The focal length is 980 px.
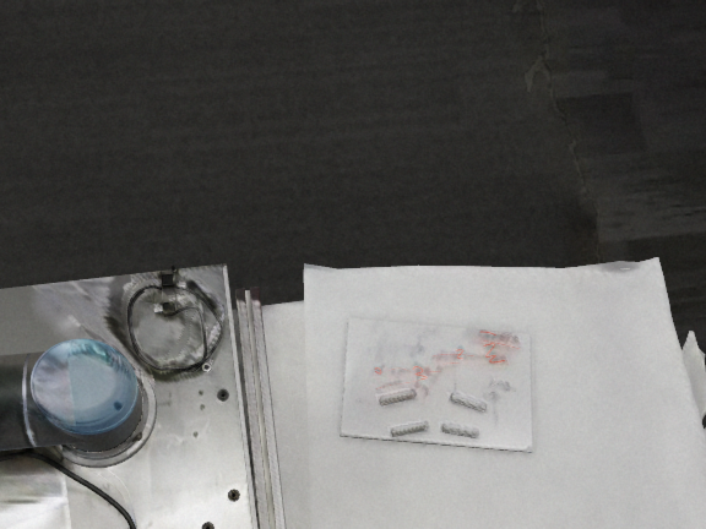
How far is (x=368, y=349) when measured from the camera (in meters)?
1.582

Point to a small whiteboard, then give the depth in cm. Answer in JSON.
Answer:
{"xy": [395, 360], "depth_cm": 157.9}

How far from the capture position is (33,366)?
1.187m

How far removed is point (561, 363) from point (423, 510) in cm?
33.6

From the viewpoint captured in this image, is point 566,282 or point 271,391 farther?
point 566,282

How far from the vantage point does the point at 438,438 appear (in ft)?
5.035

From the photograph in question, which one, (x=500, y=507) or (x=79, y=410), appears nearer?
(x=79, y=410)

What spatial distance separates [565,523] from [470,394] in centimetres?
24.2

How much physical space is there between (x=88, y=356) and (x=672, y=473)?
919 millimetres

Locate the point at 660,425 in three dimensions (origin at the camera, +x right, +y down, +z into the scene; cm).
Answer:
(49.0, 25.7, 157.2)

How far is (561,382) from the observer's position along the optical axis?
159.5cm

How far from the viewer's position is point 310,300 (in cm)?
161.3

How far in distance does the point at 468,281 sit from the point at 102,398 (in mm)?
699

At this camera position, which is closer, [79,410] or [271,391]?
[79,410]

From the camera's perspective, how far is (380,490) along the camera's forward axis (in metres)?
1.502

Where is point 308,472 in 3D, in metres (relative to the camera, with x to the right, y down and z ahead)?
(-0.069, 0.319, 1.505)

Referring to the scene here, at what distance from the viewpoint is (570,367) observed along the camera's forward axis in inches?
63.22

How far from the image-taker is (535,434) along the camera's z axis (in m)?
1.557

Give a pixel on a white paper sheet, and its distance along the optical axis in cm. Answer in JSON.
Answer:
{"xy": [606, 361], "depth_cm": 161.5}
